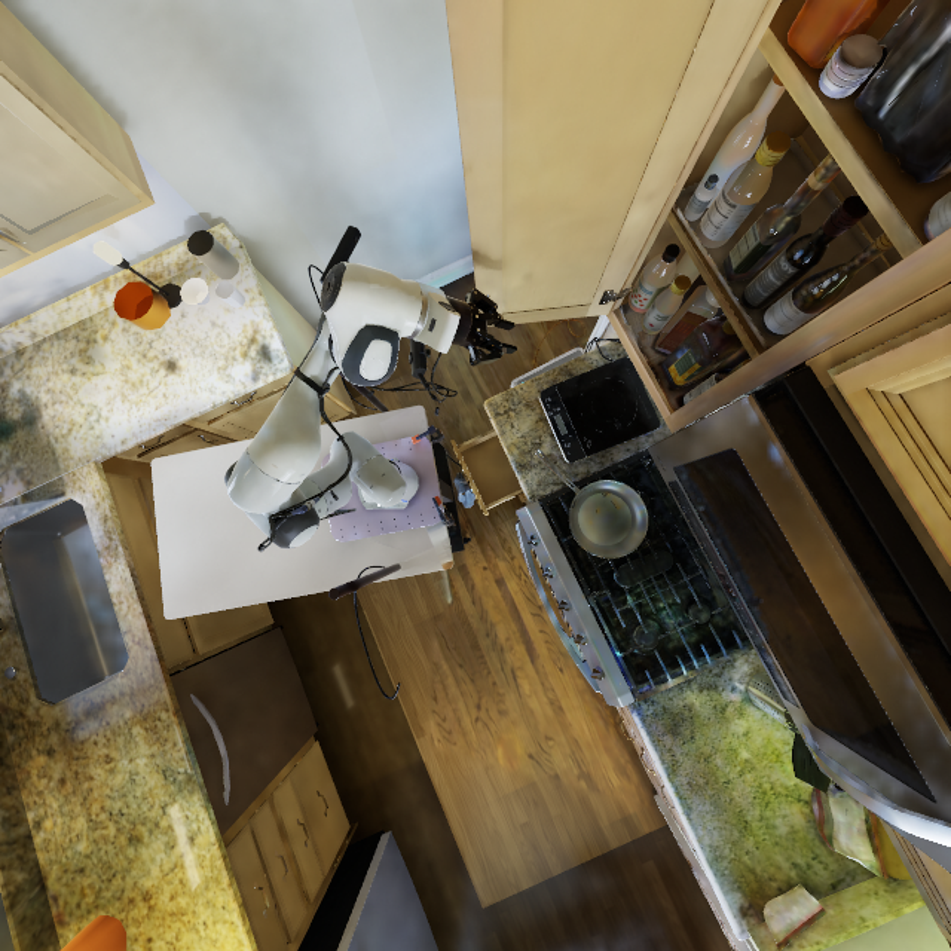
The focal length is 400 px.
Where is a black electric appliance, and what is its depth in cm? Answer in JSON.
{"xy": [580, 404], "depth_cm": 143.9}
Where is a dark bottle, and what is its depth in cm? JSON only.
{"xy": [751, 257], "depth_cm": 60.9}
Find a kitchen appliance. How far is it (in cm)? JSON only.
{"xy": [757, 562], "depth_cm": 69.8}
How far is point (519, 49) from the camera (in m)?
0.43
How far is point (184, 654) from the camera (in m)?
1.64
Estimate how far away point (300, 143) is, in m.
1.47
